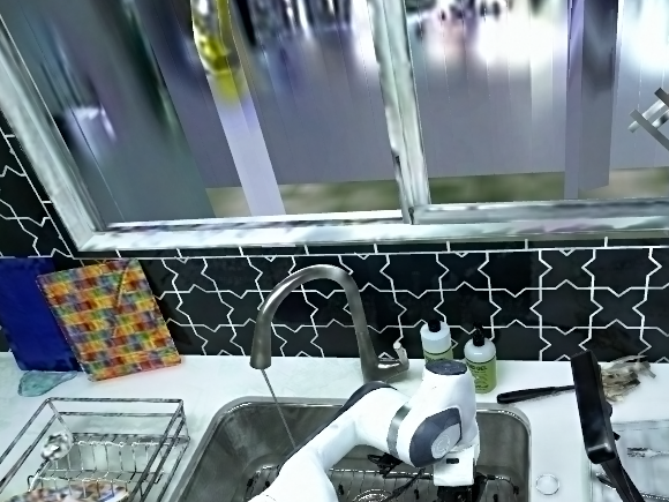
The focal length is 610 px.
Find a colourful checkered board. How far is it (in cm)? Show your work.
Location: (117, 297)
Edges: (65, 338), (155, 300)
Apparent size = √((155 - 65)² + (338 - 300)²) = 98 px
Actual size ≈ 24.6 cm
Distance from the camera = focal length · actual size / apparent size = 610 · 24.6 / 98 = 153.1 cm
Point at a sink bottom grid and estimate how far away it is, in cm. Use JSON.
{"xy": [496, 501], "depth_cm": 139.9}
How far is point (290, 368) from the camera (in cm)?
150.8
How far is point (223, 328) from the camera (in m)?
1.52
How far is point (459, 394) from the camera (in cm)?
95.0
